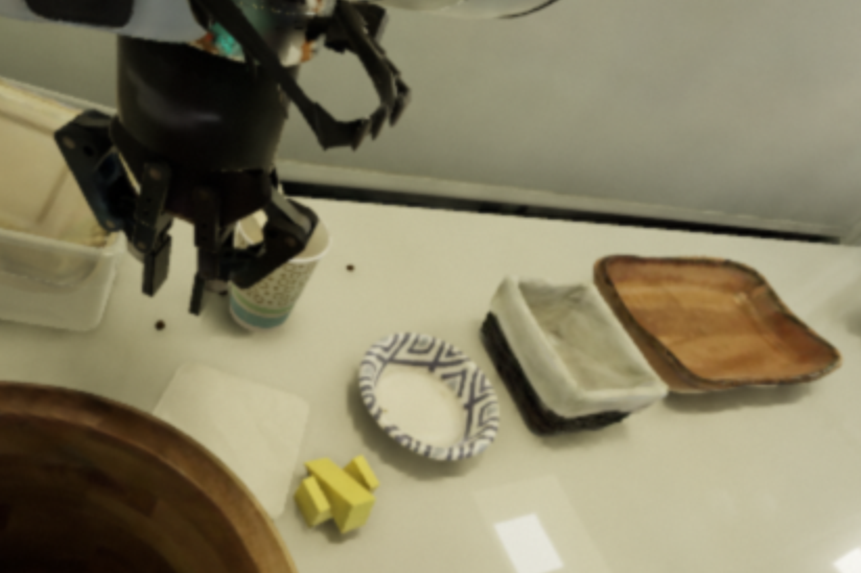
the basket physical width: 21.4 cm
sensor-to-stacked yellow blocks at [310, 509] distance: 43.4 cm
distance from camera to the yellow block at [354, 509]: 42.4 cm
